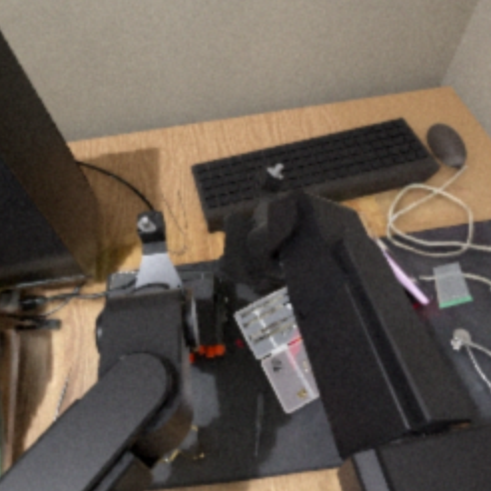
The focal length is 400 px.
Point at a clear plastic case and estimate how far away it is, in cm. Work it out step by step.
Position in the image: (288, 356)
Edges: (259, 300), (311, 399)
Apparent span = √((311 - 259)² + (399 - 300)²) = 112 px
Physical span ≈ 13.2 cm
Depth = focal length · physical span / apparent span = 400 · 13.2 / 112 = 47.1 cm
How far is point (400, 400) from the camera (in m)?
0.237
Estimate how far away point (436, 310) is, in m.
0.509
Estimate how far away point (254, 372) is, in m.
0.482
